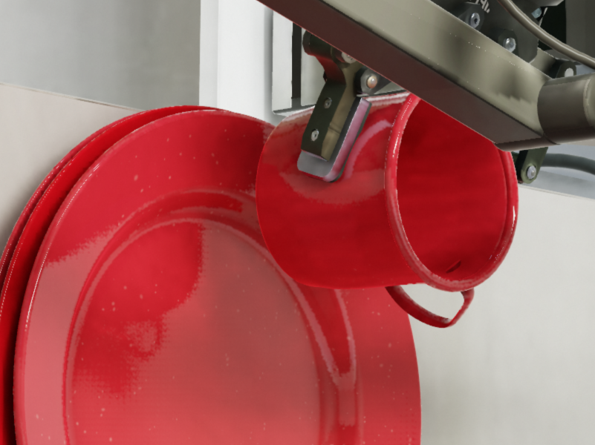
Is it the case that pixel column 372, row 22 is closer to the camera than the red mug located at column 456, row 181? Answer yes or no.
Yes.
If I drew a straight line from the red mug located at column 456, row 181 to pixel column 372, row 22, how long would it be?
25 cm.
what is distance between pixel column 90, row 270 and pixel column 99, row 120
8 cm.
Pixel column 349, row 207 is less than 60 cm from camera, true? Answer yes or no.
No.
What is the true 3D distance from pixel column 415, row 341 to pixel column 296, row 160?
22 cm.
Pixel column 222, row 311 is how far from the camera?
125 cm.
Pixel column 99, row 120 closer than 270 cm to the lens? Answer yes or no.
Yes.
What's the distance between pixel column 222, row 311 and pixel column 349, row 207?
12 cm.
